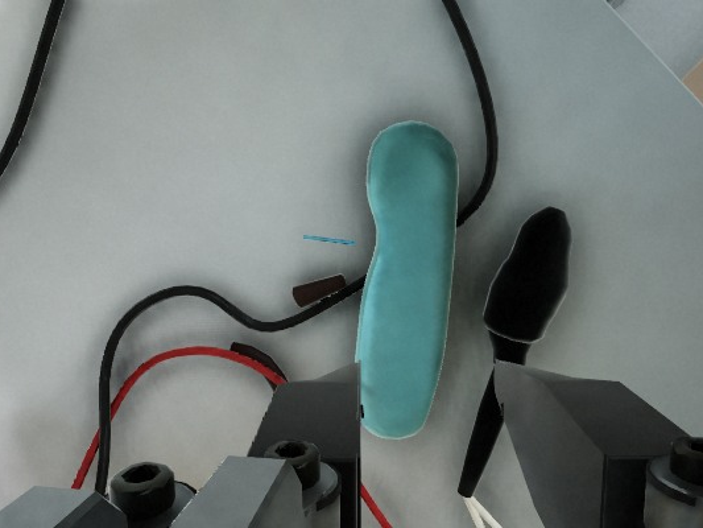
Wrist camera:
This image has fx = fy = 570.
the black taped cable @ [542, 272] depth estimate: 15.8 cm.
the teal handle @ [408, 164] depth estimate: 15.3 cm.
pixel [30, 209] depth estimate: 18.2 cm.
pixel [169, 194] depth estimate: 17.9 cm.
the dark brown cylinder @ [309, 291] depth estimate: 17.8 cm.
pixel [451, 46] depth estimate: 16.8 cm.
